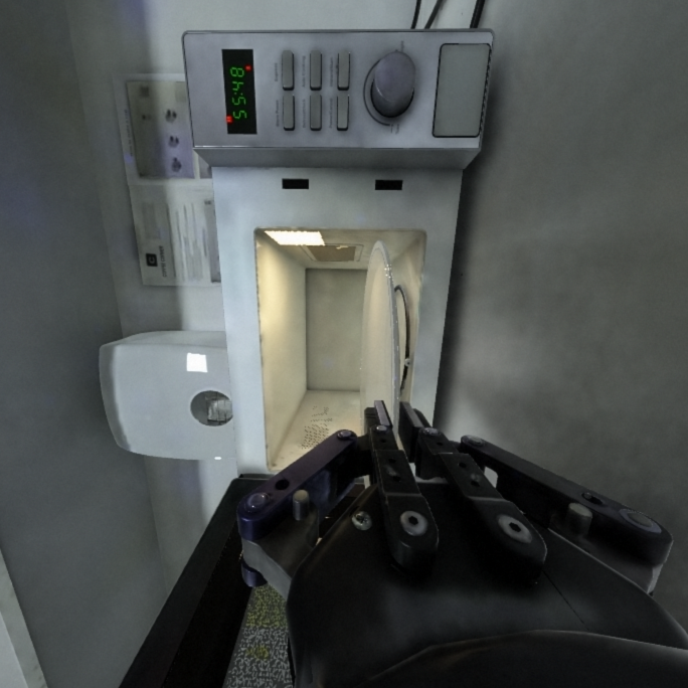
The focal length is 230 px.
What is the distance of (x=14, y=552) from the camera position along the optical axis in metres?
0.353

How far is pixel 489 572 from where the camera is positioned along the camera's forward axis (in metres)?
0.053

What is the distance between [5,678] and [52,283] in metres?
0.672

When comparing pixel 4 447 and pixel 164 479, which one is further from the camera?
pixel 164 479

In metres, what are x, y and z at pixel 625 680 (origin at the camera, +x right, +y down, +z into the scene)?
(0.028, 0.034, 0.022)

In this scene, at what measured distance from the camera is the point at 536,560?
0.049 meters

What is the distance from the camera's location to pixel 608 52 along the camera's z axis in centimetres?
11.3

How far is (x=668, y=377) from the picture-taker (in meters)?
0.084

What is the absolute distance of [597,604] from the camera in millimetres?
48

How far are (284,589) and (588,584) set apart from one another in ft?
0.242

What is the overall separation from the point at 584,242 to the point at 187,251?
62.9 centimetres

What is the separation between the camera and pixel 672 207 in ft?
0.285

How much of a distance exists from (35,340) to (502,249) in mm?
692

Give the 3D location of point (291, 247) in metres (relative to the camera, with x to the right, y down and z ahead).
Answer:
(-0.073, -0.129, 0.315)

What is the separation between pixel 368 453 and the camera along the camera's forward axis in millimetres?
105

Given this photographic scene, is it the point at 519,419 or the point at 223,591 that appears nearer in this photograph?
the point at 519,419

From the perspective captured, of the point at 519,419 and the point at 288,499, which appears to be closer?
the point at 288,499
